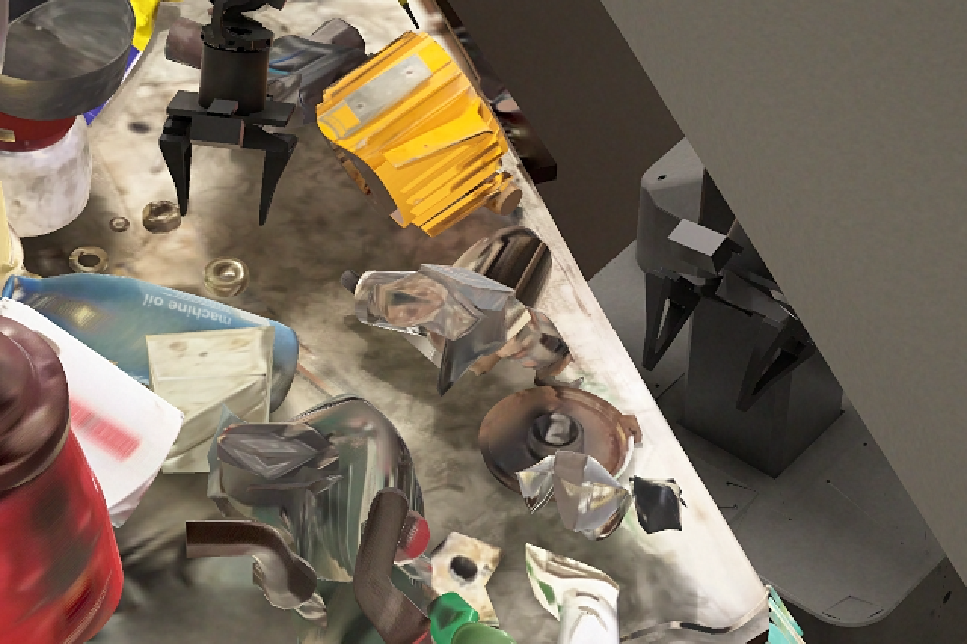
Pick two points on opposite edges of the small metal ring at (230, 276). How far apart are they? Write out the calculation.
Physical span ≈ 3.9 cm
Edges: (204, 276), (248, 276)
Span in the image = 248 - 204 = 44 px
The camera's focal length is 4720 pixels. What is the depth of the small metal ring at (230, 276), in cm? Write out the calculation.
Distance from the camera = focal length × physical span / span in the image = 4720 × 3.9 / 44 = 418.4 cm
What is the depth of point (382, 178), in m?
4.067
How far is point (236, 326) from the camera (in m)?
3.943
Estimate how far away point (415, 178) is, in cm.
408.1
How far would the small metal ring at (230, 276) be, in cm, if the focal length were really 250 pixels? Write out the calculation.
Distance from the camera = focal length × physical span / span in the image = 250 × 3.9 / 44 = 22.2 cm
